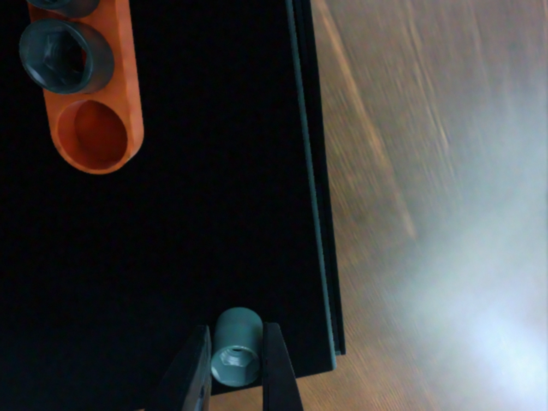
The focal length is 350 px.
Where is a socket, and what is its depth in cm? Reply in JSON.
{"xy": [54, 43], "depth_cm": 7.2}
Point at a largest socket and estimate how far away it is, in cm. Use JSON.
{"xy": [233, 359], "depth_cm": 11.3}
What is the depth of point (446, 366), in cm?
27.2
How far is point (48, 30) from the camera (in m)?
0.068
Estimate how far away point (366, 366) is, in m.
0.264
